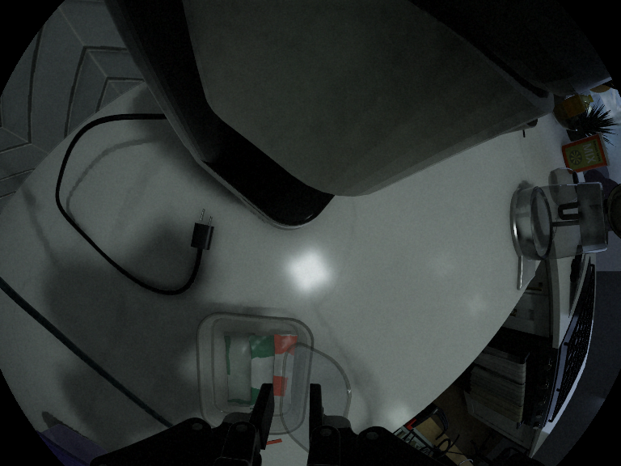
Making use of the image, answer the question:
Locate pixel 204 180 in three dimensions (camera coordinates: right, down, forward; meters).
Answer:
(-0.114, -0.057, 0.230)

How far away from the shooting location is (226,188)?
0.772ft

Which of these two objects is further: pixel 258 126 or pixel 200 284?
pixel 200 284

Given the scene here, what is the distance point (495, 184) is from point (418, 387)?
1.247ft

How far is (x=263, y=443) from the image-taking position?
7.8 cm

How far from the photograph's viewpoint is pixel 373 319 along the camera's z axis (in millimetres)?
263

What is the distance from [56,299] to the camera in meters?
0.169

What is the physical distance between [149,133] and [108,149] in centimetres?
6.2

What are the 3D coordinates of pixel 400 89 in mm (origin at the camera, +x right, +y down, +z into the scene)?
(12, -20, 26)

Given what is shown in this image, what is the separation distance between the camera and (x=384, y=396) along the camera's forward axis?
261 millimetres

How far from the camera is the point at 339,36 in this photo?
0.075 ft

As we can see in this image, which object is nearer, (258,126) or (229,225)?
(258,126)

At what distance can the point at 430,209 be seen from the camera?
29.2 cm

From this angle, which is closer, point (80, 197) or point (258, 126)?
point (258, 126)

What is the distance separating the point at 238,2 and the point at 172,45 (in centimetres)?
6.3

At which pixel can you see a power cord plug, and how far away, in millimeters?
(203, 236), 212 millimeters

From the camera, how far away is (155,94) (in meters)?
0.100

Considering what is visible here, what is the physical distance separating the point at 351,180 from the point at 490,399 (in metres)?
1.600
